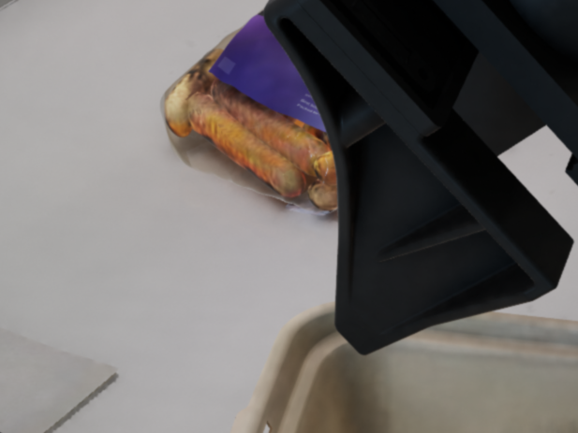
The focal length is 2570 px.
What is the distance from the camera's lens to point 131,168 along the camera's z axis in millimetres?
949

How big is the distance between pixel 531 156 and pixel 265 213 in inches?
3.80

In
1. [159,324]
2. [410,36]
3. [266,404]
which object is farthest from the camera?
[159,324]

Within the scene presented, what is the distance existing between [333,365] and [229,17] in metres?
0.331

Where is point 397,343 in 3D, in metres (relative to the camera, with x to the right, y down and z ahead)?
(0.031, 0.037, 0.738)

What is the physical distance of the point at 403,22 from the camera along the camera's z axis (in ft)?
2.069

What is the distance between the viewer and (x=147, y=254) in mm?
898

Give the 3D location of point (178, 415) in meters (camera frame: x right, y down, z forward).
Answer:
(-0.035, 0.063, 0.815)

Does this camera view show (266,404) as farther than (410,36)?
Yes

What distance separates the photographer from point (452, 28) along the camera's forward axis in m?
0.645

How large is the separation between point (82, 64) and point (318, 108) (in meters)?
0.404

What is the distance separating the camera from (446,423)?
0.739m

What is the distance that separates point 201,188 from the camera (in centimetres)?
92.9

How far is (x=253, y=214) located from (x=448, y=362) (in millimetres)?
187

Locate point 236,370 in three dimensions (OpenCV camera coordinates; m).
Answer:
(-0.017, 0.050, 0.831)

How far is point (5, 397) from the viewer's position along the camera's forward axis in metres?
0.836

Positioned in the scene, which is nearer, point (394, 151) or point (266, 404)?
point (394, 151)

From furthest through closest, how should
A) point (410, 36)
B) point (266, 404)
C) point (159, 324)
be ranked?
point (159, 324) > point (266, 404) > point (410, 36)

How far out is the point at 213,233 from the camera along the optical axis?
35.54 inches

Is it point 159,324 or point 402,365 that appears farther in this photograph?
point 159,324

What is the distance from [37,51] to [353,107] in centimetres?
42.5

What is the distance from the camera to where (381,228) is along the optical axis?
2.183ft

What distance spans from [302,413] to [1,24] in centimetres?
39.7
